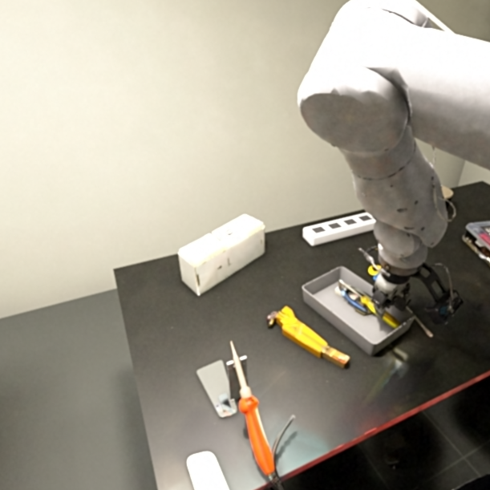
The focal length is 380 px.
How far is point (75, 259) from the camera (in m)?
1.924
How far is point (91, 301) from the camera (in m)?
2.018
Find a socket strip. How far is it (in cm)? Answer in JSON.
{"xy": [335, 232], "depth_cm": 106.6}
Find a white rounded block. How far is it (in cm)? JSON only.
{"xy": [205, 467], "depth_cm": 55.2}
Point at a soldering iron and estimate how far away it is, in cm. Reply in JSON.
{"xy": [265, 458], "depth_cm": 54.3}
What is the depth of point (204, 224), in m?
2.154
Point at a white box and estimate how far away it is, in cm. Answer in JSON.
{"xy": [199, 257], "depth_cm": 85.2}
